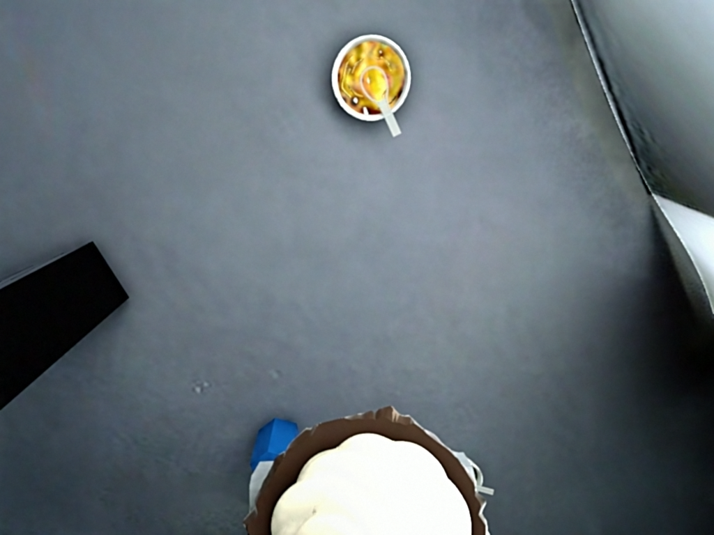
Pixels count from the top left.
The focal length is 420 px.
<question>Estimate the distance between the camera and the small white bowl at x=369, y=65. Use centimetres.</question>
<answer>about 21.2 centimetres</answer>
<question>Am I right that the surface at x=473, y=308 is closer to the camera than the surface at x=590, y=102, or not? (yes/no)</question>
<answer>no</answer>
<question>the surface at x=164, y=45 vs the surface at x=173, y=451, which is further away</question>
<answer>the surface at x=173, y=451</answer>
